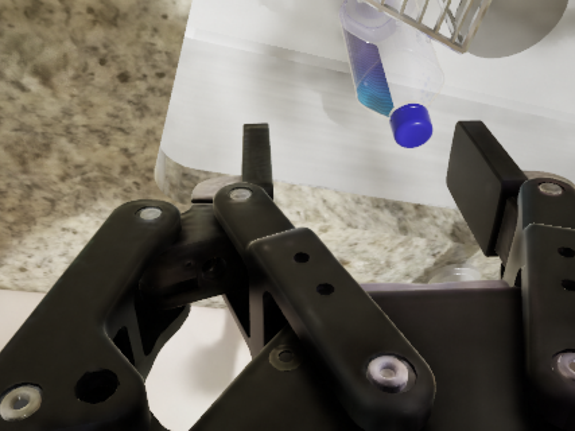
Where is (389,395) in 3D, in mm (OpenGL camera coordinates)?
(13, -23, -74)

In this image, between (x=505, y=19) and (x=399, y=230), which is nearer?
(x=399, y=230)

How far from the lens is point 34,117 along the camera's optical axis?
353 mm

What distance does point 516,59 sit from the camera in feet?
2.044

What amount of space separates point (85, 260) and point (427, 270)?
46.4 centimetres

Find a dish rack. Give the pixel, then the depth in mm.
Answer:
(457, 43), 377 mm

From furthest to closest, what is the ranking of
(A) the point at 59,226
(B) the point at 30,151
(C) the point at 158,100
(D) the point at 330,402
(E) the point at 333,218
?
1. (E) the point at 333,218
2. (A) the point at 59,226
3. (B) the point at 30,151
4. (C) the point at 158,100
5. (D) the point at 330,402

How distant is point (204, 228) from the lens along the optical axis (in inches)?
4.78

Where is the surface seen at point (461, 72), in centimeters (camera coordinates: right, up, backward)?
(18.8, 15.5, -63.0)

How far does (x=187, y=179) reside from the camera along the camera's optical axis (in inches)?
17.59

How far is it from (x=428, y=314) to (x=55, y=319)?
0.060m

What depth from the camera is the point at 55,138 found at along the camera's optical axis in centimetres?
36.7

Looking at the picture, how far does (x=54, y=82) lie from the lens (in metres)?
0.333

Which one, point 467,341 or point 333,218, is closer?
point 467,341

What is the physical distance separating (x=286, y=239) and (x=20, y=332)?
1.75 inches

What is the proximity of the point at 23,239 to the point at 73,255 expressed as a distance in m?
0.040

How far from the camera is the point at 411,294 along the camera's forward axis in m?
0.100

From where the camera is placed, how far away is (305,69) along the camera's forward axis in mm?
592
